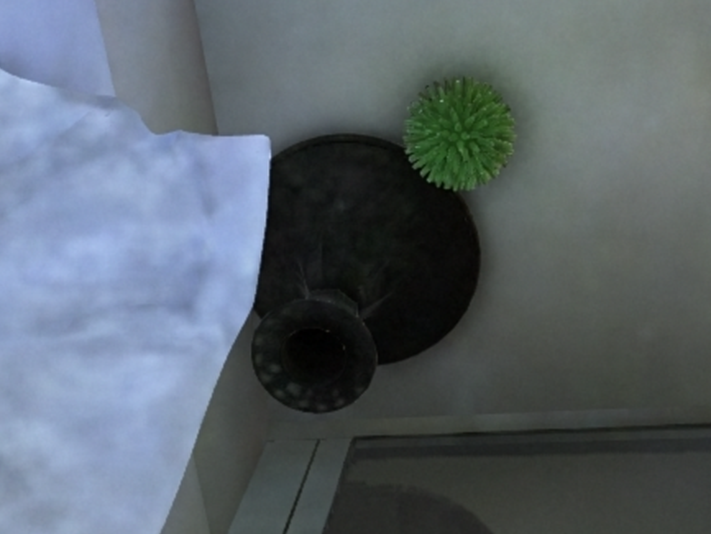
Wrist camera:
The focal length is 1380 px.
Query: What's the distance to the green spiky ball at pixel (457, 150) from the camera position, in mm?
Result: In camera coordinates, the green spiky ball at pixel (457, 150) has a depth of 478 millimetres.
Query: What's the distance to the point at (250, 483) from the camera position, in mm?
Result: In camera coordinates, the point at (250, 483) has a depth of 530 millimetres.
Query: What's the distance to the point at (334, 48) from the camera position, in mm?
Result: In camera coordinates, the point at (334, 48) has a depth of 505 millimetres.
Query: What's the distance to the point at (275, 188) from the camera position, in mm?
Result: In camera coordinates, the point at (275, 188) has a depth of 521 millimetres.
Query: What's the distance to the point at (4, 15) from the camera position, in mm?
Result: In camera coordinates, the point at (4, 15) has a depth of 304 millimetres.
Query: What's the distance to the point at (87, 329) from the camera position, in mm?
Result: In camera coordinates, the point at (87, 329) has a depth of 309 millimetres.
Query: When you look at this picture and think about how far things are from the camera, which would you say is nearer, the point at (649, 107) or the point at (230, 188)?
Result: Of the point at (649, 107) and the point at (230, 188), the camera is closer to the point at (230, 188).
